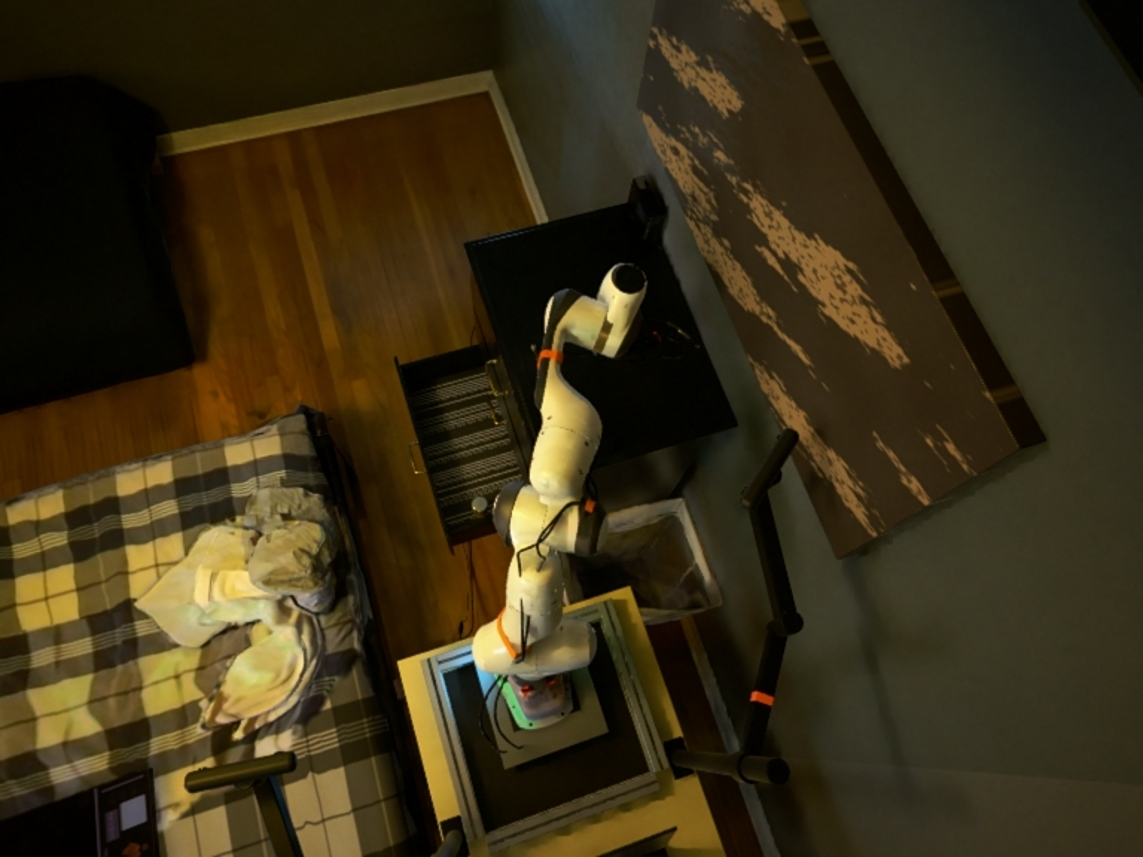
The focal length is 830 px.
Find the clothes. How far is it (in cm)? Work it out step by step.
Pixel: (277, 560)
Edges: (203, 534), (316, 675)
Size in pixels = √((316 − 203)² + (675 − 534)²) = 181 px
Actual size ≈ 51.9 cm
Depth = focal length × actual size / size in pixels = 830 × 51.9 / 181 = 238.0 cm
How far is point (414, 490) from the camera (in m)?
3.098
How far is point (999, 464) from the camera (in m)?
1.080
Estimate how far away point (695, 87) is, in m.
1.621
